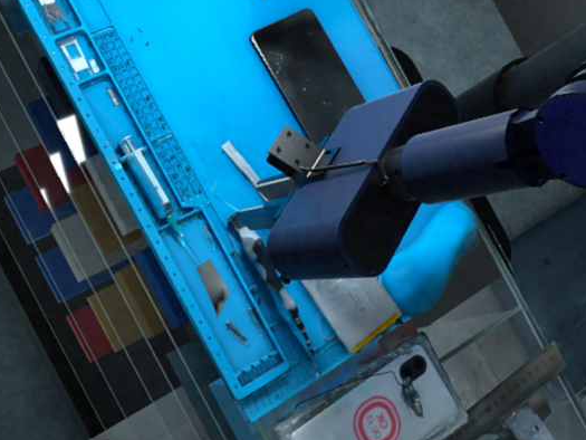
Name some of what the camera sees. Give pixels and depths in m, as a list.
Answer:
- syringe [140,170]: 0.696 m
- silver battery pack [367,316]: 0.750 m

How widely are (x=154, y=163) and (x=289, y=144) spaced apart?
0.158 meters

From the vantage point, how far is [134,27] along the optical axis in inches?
29.02

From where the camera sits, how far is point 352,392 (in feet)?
2.395

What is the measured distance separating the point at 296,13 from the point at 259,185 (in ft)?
0.621

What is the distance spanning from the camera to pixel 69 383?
1707 millimetres

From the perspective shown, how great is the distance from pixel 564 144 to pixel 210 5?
0.415 m

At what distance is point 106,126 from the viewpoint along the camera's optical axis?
70.8cm

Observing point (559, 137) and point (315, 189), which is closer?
point (559, 137)

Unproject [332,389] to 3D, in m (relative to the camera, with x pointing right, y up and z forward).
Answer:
(0.034, -0.147, 0.727)

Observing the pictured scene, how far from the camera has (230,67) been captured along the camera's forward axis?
30.07 inches

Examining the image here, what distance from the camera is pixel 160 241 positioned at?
27.39 inches

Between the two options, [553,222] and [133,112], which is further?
[553,222]

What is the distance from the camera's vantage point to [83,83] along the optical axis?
0.702m

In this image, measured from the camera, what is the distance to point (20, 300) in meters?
1.706

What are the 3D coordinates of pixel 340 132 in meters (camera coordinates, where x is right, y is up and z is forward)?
(0.036, 0.066, 0.629)

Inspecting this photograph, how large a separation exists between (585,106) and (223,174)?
369 millimetres

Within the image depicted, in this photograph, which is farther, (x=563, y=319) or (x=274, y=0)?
(x=563, y=319)
